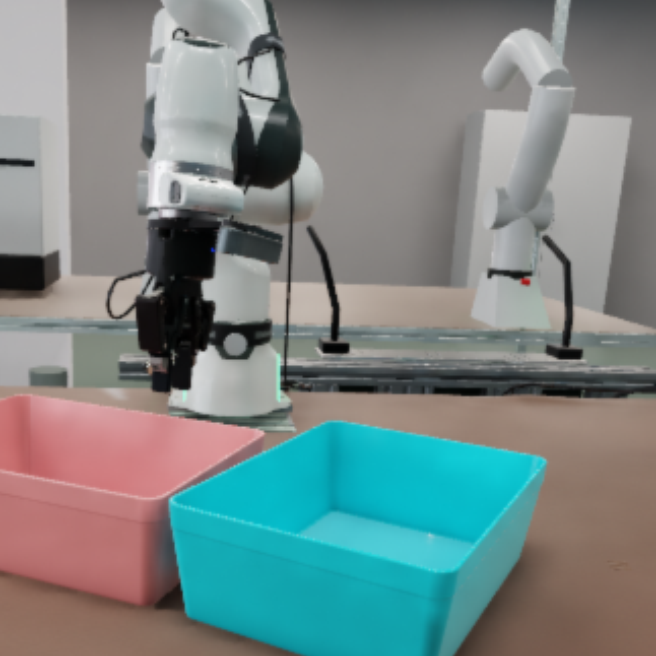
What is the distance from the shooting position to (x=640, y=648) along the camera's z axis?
68.3 centimetres

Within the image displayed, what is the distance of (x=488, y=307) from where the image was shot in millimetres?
2591

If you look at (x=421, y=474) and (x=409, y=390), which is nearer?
(x=421, y=474)

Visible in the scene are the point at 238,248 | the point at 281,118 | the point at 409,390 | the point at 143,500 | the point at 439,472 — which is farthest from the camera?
the point at 409,390

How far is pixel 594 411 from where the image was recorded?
151.8 centimetres

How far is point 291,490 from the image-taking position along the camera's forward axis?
84.8 centimetres

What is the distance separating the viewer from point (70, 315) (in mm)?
2296

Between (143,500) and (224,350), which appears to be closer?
(143,500)

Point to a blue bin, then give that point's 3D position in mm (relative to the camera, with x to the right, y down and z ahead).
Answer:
[328, 514], at (-1, 209, 922)

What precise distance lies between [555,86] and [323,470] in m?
1.809

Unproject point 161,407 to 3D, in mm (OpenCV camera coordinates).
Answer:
(-276, 131, 1361)

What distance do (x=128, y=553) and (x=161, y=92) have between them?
1.551 ft

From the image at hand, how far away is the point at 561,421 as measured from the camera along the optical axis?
1430mm

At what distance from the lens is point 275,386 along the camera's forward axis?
1296mm

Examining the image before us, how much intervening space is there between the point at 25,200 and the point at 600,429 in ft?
6.299

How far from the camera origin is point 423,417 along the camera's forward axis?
140.1cm

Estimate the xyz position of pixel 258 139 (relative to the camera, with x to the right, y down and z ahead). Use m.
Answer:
(-0.079, -0.208, 0.960)

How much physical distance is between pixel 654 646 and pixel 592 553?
189mm
